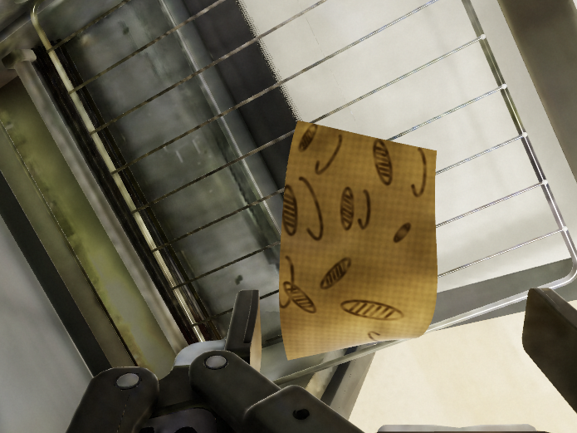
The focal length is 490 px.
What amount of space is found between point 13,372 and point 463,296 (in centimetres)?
22.5

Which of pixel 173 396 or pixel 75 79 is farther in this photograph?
pixel 75 79

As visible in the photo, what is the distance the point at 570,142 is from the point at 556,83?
0.029 meters

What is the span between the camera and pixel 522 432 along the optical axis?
92mm

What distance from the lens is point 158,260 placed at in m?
0.277

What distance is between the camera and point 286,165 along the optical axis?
306 mm

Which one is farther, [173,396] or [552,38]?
[552,38]

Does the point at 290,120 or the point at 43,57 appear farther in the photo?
the point at 43,57

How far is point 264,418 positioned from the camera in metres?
0.088

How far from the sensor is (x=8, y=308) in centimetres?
16.0

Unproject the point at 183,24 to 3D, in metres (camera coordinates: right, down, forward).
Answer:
(-0.052, -0.096, 0.244)

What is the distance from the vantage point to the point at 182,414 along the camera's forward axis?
0.105 metres

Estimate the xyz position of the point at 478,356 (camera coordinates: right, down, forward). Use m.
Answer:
(0.129, 0.095, 0.334)

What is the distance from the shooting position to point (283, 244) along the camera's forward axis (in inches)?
8.14

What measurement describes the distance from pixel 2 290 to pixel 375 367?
268 millimetres

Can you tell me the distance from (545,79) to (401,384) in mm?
229

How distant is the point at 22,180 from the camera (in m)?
0.173
